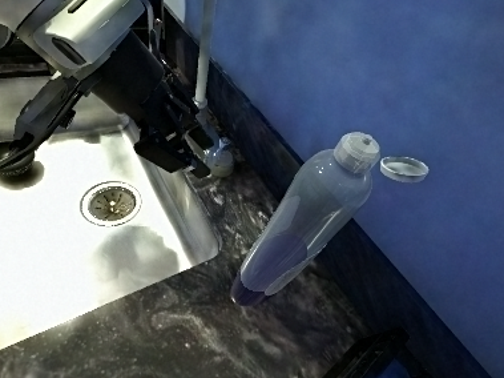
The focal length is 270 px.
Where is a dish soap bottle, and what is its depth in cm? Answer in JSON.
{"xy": [299, 212], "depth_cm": 21.1}
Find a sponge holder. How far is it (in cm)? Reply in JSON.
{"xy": [371, 374], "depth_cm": 25.8}
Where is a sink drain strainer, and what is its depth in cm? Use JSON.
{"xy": [123, 202], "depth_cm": 60.8}
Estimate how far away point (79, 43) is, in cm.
18.9
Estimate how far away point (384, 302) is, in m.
0.349
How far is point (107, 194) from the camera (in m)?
0.602
